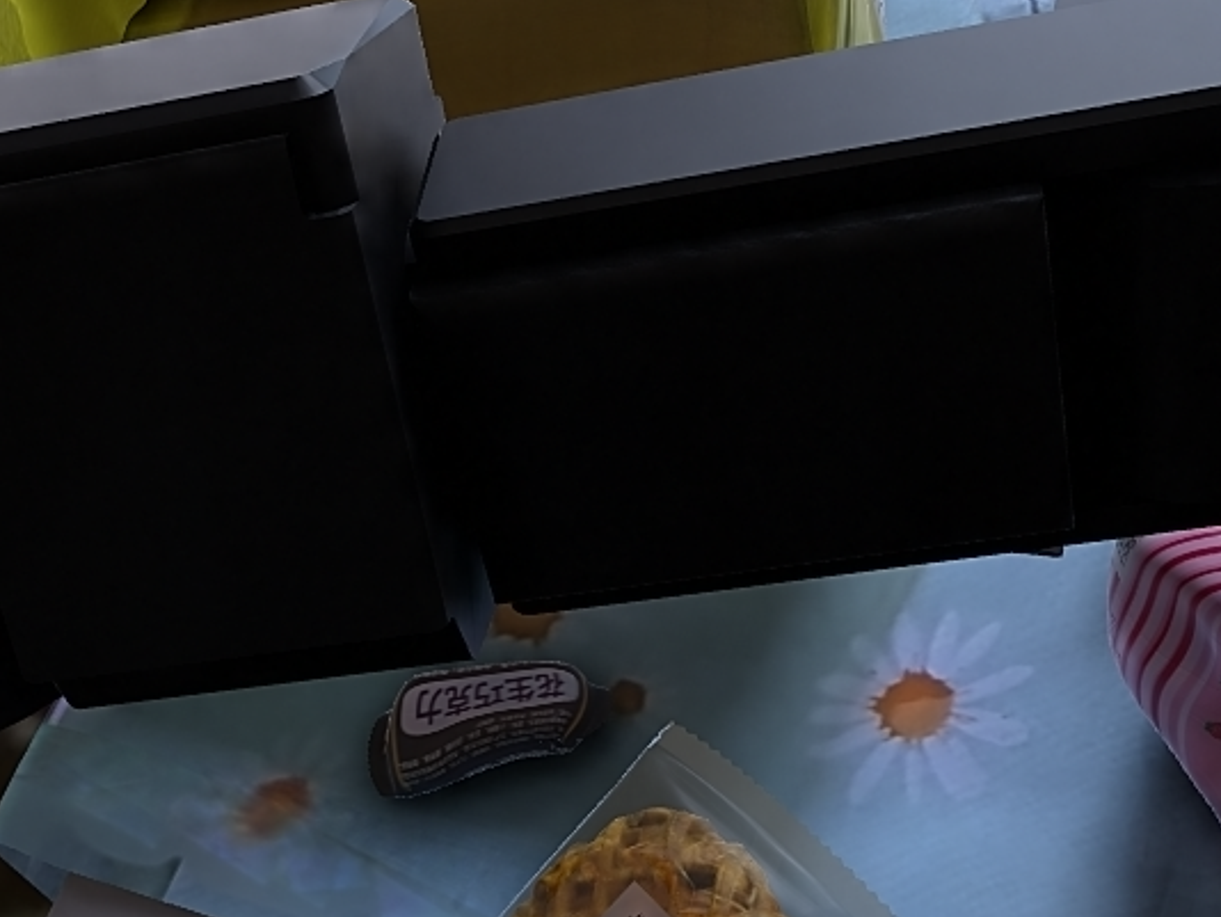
Query: Tell me the actual length of the brown chocolate candy. (in m) Leave out the unit.
Result: 0.076
Query: how wide is the brown chocolate candy, more than 0.02 meters? Return a boolean.
Result: True
